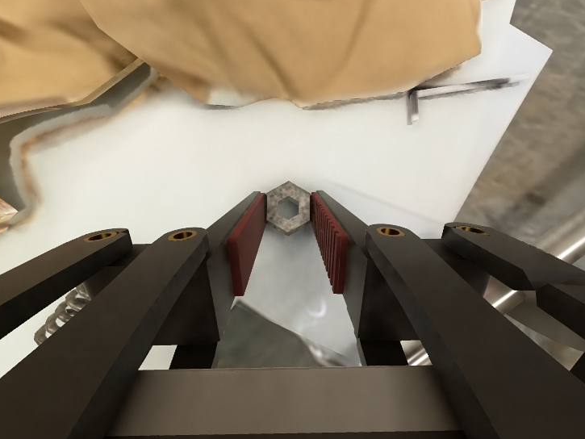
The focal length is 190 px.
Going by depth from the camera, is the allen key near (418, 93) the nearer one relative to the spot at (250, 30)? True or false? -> False.
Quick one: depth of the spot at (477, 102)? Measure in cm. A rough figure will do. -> 14 centimetres.
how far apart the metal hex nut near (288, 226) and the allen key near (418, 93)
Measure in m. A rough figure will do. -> 0.13 metres.
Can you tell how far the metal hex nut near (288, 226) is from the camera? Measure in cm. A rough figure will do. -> 11 centimetres.
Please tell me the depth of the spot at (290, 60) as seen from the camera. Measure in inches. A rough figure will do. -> 4 inches.
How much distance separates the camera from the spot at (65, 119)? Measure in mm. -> 132 millimetres.
